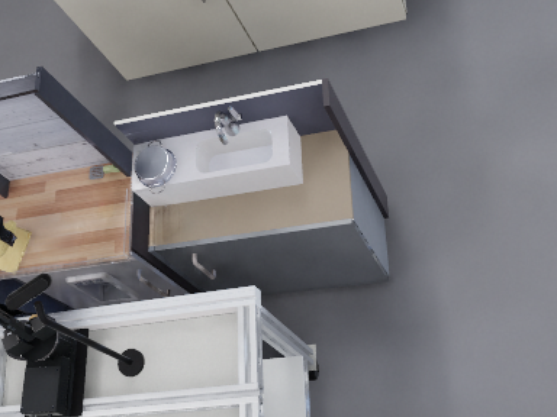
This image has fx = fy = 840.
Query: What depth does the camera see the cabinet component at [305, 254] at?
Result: 202 centimeters
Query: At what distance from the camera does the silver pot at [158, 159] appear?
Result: 190 centimeters
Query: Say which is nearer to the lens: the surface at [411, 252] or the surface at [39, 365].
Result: the surface at [39, 365]
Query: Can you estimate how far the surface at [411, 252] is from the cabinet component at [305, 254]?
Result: 35 centimeters
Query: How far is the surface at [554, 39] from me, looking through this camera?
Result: 234 centimeters
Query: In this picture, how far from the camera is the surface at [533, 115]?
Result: 228 centimeters
